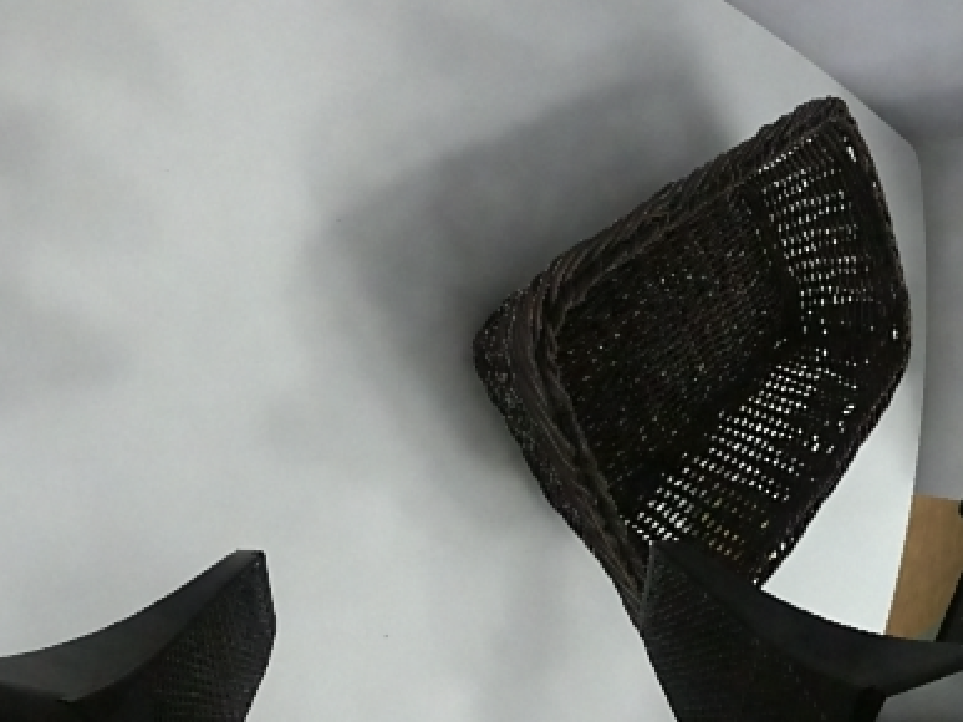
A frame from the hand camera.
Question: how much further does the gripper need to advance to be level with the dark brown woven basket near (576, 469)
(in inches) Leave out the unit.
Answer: 4

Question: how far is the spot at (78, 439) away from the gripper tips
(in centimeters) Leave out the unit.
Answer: 20

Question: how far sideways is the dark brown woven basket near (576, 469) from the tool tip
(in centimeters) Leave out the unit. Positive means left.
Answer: -4

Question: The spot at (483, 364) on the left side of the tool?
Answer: nope

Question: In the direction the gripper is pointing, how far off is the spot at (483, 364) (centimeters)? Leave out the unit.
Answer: 18

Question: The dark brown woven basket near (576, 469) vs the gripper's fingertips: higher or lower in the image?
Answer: higher

